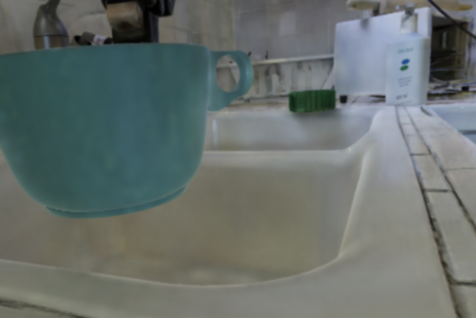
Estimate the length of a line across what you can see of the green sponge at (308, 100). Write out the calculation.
Physical size ≈ 9.9 cm
Edge pixels: (289, 100), (336, 100)
Size in pixels = 336 - 289 = 47 px
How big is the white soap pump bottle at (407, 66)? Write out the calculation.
Physical size ≈ 14.2 cm
Edge pixels: (406, 105), (409, 33)
Size in pixels = √((409 - 406)² + (105 - 33)²) = 72 px
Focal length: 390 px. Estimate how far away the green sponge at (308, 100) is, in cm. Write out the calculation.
Distance = focal length × physical size / size in pixels = 390 × 9.9 / 47 = 82.1 cm
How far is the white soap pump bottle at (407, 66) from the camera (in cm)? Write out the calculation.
Distance = focal length × physical size / size in pixels = 390 × 14.2 / 72 = 76.9 cm
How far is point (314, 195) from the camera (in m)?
0.482
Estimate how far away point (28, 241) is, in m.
0.503
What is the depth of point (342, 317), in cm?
11.1
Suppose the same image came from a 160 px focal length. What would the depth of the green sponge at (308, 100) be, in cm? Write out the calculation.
Distance = focal length × physical size / size in pixels = 160 × 9.9 / 47 = 33.7 cm
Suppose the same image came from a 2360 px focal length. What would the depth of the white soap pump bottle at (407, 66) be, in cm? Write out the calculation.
Distance = focal length × physical size / size in pixels = 2360 × 14.2 / 72 = 465.4 cm
